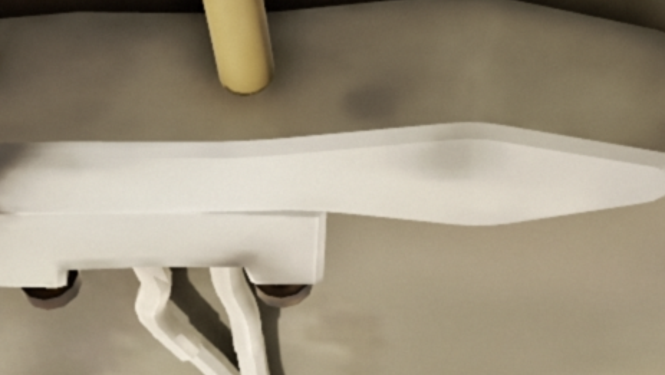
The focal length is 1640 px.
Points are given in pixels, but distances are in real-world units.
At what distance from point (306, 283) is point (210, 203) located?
0.046ft

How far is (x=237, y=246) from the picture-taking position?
12.7 centimetres

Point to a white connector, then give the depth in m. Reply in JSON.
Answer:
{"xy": [76, 186], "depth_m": 0.119}

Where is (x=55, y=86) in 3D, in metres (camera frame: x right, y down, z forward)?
(-0.020, -0.007, 0.119)

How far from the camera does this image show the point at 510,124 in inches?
4.46

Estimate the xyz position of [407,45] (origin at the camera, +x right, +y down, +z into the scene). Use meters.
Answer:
(0.005, -0.010, 0.117)

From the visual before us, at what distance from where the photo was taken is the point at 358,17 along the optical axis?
0.120 meters

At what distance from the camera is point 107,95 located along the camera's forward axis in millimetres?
118

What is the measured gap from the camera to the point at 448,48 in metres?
0.117

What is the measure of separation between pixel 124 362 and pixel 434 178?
6.4 cm

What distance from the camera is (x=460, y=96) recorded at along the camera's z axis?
0.114m

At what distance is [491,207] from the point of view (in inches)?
4.71

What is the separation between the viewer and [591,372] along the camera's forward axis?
170 millimetres
